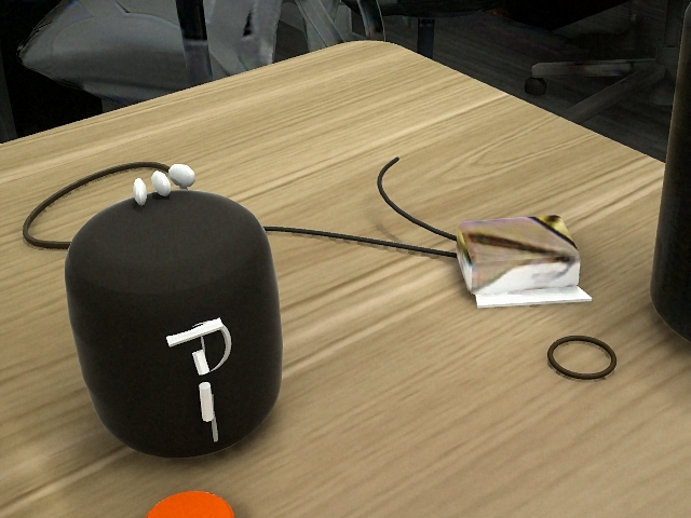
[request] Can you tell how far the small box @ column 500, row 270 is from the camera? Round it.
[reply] 54 cm
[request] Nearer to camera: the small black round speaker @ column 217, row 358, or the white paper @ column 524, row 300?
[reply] The small black round speaker
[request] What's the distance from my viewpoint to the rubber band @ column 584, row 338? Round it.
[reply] 51 cm
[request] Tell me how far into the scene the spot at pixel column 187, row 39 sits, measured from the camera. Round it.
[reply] 126 cm
